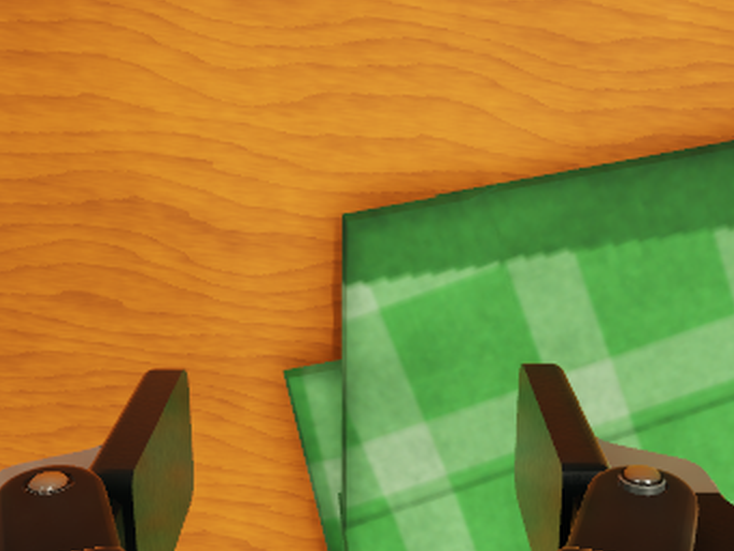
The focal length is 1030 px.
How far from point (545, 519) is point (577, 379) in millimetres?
83

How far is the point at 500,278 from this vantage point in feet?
0.671

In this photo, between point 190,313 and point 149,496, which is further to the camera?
point 190,313

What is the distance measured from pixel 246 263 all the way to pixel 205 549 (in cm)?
7.4

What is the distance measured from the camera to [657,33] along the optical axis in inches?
7.57

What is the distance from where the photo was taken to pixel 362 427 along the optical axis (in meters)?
0.215

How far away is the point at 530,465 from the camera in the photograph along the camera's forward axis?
144 millimetres

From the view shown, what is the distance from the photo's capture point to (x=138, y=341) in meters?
0.218

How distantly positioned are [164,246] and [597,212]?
8.6cm

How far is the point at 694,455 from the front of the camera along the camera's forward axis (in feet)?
0.703

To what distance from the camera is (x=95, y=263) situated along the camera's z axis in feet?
0.690

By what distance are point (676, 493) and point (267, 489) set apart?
0.138m

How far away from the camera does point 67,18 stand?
191 mm

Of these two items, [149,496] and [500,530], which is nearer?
[149,496]

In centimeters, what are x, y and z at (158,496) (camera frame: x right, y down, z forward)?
(-2.7, 2.9, 13.4)

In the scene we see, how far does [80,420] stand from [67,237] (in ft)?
0.141

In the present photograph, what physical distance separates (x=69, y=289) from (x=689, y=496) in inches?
5.59

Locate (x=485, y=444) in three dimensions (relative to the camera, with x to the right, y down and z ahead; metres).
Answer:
(0.025, 0.036, 0.216)

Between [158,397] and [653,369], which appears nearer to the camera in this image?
[158,397]

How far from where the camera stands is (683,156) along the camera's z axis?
0.198m

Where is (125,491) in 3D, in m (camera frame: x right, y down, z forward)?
(-0.028, 0.025, 0.120)
